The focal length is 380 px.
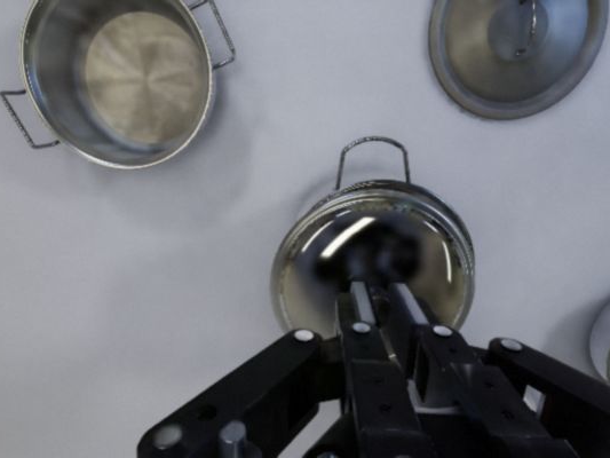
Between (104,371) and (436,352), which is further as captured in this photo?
(104,371)

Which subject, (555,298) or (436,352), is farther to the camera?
(555,298)

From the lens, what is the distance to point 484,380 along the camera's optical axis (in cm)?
9.0

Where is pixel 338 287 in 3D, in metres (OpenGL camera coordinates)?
(0.014, -0.026, -0.165)

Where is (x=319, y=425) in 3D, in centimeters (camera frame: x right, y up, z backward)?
(1.2, -15.6, -30.1)

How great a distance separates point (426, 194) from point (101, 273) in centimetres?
22.6

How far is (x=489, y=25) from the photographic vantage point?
219 millimetres

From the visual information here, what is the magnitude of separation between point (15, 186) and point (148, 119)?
10.4cm

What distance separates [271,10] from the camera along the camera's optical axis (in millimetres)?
221

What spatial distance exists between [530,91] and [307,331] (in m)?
0.212

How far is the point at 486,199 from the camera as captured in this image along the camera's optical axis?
0.820 feet

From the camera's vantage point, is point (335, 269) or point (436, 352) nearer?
point (436, 352)

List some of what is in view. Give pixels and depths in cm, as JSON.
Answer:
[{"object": "open silver pot", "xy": [142, 77], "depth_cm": 23.0}]

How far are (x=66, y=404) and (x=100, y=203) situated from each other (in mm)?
172

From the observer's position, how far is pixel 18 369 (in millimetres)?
290

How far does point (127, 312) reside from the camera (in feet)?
0.904

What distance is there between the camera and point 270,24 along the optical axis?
22.3 cm

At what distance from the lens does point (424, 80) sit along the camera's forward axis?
0.756 feet
